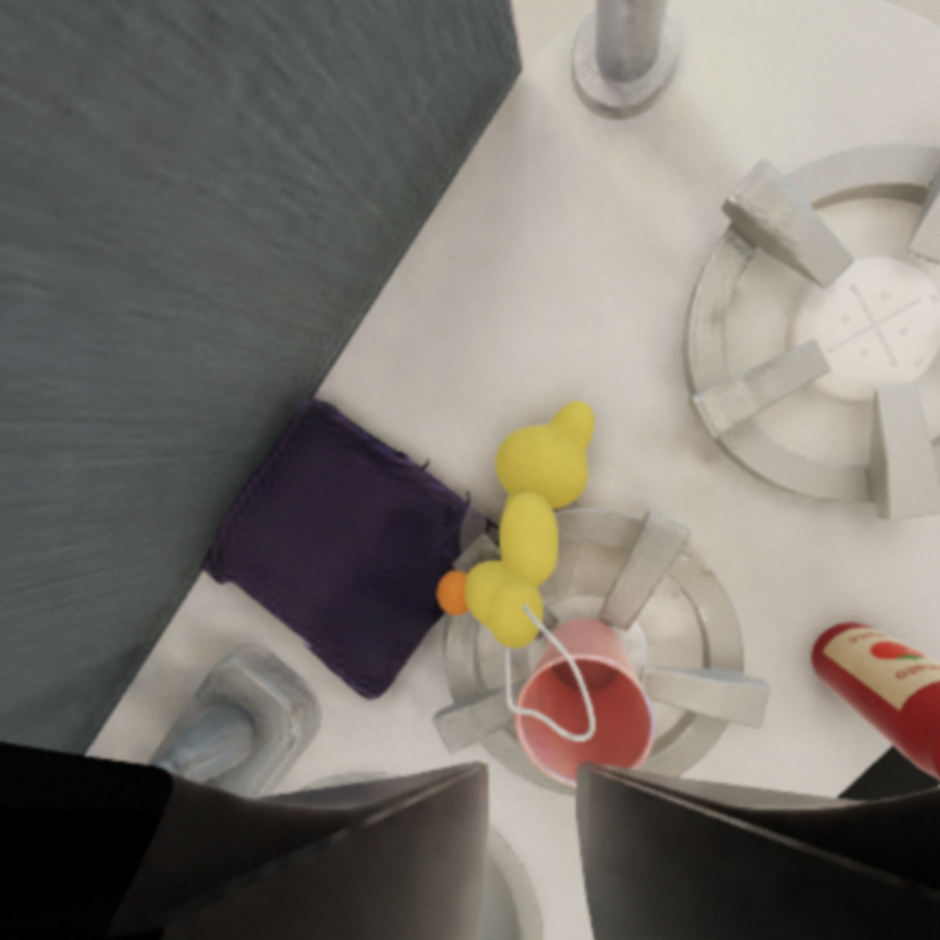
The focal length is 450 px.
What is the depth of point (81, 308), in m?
0.113
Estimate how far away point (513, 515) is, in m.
0.157
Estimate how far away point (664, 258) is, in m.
0.183
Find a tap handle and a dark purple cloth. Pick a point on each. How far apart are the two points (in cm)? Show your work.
Tap handle: at (203, 740), depth ≈ 19.2 cm
Dark purple cloth: at (363, 546), depth ≈ 20.5 cm
Difference across the image ≈ 10.4 cm
Depth difference = 20.5 - 19.2 = 1.3 cm
Total distance = √(difference across the image² + depth difference²) = √(10.4² + 1.3²) = 10.5 cm
